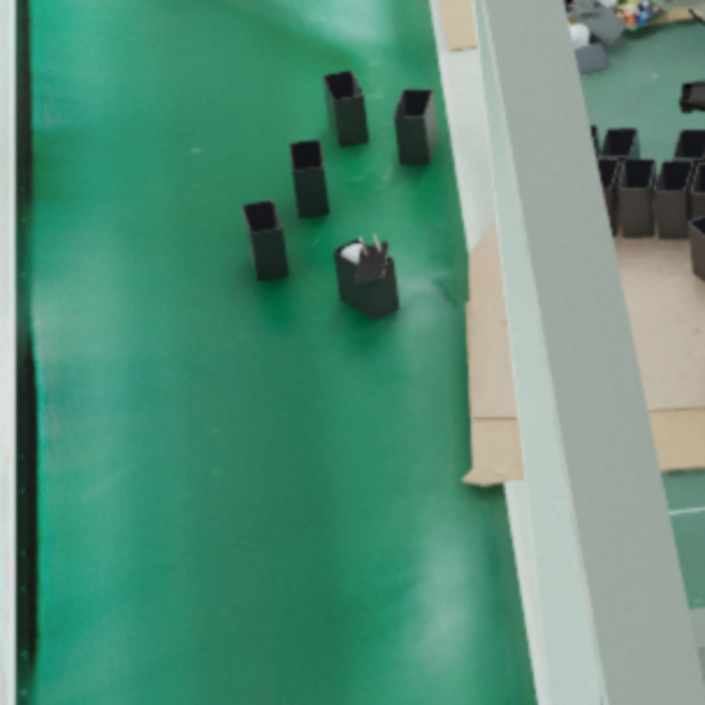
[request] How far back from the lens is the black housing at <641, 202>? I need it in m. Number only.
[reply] 4.43
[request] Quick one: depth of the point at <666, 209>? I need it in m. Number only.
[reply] 4.42
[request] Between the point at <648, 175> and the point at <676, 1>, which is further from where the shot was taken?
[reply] point at <648, 175>
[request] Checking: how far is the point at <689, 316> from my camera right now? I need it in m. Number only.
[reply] 4.32
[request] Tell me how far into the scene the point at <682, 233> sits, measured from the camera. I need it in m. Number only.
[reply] 4.43
